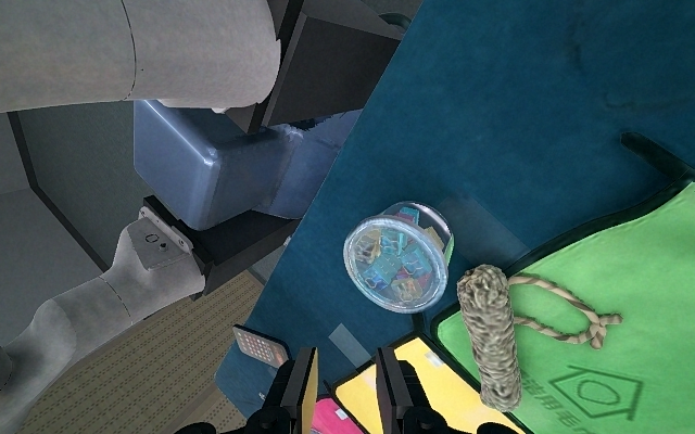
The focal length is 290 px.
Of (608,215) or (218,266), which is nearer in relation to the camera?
(608,215)

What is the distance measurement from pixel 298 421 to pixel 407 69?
0.907 feet

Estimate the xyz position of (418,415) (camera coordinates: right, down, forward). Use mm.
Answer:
(20, 55, 79)

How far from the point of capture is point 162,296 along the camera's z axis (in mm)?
560

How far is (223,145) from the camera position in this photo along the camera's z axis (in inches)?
17.52

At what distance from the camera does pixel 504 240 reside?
28.0cm

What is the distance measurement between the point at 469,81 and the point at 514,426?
0.408 m

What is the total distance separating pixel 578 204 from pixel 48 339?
0.715 m

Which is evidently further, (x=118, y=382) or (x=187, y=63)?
(x=118, y=382)

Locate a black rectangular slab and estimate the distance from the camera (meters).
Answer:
[262, 343], 0.609 meters

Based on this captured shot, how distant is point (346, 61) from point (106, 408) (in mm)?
1593

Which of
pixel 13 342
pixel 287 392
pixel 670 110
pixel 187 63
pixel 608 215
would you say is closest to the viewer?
pixel 287 392

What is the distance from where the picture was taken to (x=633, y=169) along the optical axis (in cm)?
21.3

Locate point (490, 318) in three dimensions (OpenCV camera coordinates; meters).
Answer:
(0.133, 0.095, 0.267)

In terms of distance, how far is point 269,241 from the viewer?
77.3cm

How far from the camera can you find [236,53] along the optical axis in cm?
27.9

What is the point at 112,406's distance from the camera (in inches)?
46.42

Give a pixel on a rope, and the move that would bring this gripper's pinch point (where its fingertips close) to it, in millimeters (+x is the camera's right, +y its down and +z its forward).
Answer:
(485, 301), offset (127, 11, 146)

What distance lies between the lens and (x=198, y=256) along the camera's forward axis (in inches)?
23.08
